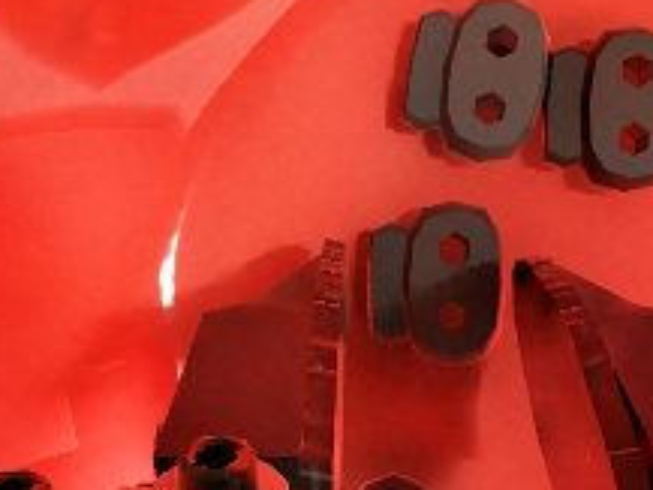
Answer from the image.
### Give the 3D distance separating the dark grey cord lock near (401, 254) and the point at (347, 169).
Measured in 3D, the distance from the dark grey cord lock near (401, 254) to the point at (347, 169) is 0.015 m.

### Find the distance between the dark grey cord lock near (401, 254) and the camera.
The distance from the camera to the dark grey cord lock near (401, 254) is 0.133 m.

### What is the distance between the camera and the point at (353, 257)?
From where the picture was taken, the point at (353, 257) is about 0.139 m away.

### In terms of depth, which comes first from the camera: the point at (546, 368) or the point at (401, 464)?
In the depth comparison of the point at (546, 368) and the point at (401, 464), the closer one is the point at (546, 368).

